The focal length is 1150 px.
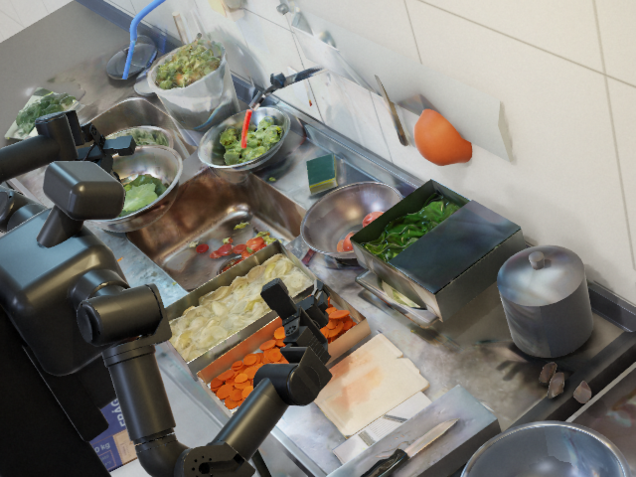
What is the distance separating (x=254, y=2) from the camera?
300.0 centimetres

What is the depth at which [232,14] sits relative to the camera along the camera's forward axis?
3.066m

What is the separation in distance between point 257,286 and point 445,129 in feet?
1.972

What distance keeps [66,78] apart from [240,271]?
1.393 meters

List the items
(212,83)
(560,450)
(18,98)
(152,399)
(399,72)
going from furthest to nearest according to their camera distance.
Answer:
(18,98) → (212,83) → (399,72) → (560,450) → (152,399)

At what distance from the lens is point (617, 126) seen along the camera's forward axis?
200.8 centimetres

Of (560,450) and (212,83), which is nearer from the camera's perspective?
(560,450)

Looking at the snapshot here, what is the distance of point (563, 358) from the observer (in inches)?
91.68

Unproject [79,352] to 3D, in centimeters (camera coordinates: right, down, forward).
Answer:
(-44.7, 21.4, 216.3)

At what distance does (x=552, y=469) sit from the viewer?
217.1 centimetres

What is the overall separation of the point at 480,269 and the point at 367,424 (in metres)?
0.400

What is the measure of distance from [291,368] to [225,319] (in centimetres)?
57.4

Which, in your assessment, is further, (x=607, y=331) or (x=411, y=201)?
(x=411, y=201)

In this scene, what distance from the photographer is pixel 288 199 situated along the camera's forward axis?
2997 millimetres

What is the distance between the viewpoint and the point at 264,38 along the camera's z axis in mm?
3086

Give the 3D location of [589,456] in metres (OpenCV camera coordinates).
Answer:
(0.501, 0.402, 2.124)

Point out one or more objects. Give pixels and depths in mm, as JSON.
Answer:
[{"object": "dark cover plate", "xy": [483, 232], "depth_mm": 2448}, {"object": "hanging utensil", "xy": [402, 137], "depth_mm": 2703}, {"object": "metal pot", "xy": [564, 320], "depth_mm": 2263}, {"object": "white cutting board", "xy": [383, 379], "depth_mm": 2415}]

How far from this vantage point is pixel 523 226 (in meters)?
2.508
